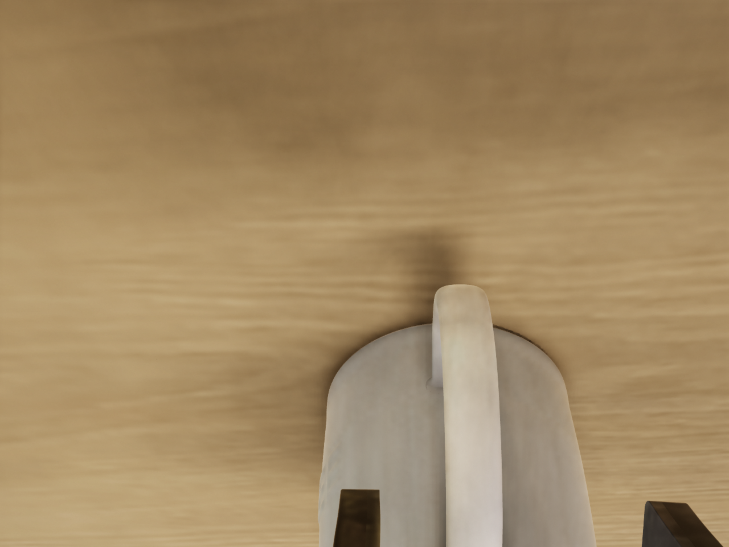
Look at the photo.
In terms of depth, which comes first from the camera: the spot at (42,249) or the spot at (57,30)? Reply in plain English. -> The spot at (57,30) is nearer.
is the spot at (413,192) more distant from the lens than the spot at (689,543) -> yes
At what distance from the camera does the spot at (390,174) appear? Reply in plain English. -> Estimated at 9.8 inches.
